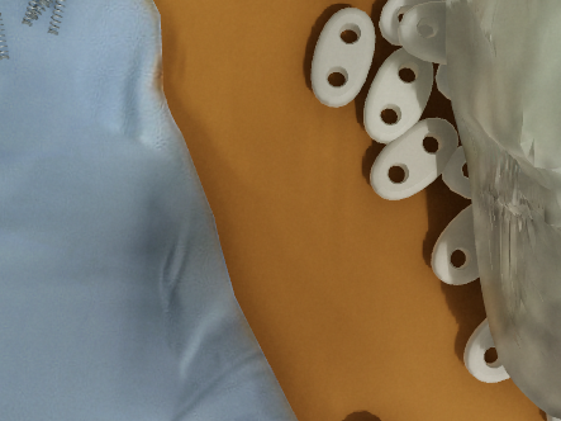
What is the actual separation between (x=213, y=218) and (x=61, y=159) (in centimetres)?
3.9

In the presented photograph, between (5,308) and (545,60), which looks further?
(5,308)

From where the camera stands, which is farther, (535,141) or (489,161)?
(489,161)

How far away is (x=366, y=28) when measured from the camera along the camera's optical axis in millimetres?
203

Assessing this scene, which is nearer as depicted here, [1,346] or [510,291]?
[510,291]

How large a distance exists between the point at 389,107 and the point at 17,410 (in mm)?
111

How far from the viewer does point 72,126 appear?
208 mm

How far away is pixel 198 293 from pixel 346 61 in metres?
0.06

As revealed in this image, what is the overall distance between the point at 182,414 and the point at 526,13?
11.2 centimetres

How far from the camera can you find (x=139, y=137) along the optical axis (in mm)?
207

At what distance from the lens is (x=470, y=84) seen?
0.591 ft

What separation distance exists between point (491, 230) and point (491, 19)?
43 mm

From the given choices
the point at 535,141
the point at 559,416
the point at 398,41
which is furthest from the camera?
the point at 398,41

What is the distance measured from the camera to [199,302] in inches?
7.83

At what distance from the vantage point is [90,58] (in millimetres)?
208

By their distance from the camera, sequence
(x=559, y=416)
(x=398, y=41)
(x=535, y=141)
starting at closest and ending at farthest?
(x=535, y=141)
(x=559, y=416)
(x=398, y=41)

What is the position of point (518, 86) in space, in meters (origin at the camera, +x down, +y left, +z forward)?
(-0.022, -0.042, 0.159)

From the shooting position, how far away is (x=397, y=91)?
0.20 metres

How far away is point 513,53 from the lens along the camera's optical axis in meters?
0.16

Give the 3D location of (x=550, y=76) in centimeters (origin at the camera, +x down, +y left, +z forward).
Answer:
(-2.3, -4.7, 15.8)

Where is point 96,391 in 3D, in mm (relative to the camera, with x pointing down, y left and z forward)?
(42, 43, 206)

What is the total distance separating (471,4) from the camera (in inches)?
7.14
